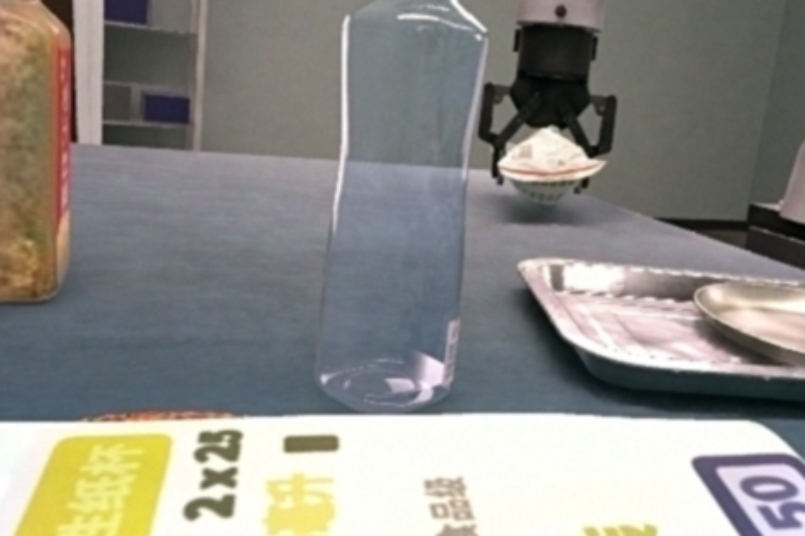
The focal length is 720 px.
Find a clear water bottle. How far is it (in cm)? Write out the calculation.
Location: (382, 358)
Opposite edges: (335, 190), (466, 201)
Size in the image = sqrt((466 - 335)**2 + (201 - 190)**2) = 131 px
Real size ~ 4.9 cm
Distance from the camera = focal length * real size / size in the image = 720 * 4.9 / 131 = 26.9 cm
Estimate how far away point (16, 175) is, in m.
0.329
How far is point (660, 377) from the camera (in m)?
0.318
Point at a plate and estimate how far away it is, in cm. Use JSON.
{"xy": [769, 331], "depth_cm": 42.5}
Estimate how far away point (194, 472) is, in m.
0.122
